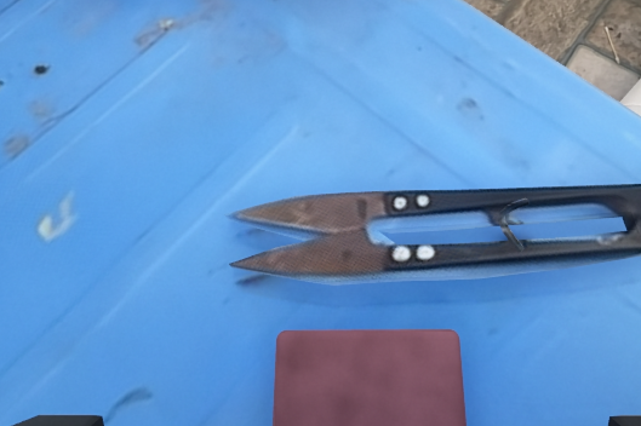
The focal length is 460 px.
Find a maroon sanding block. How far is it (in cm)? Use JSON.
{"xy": [339, 386], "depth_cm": 12.4}
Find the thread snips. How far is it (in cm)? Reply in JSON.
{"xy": [354, 246], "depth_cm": 14.4}
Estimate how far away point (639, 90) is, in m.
0.686
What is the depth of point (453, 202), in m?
0.148
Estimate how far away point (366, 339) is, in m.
0.128
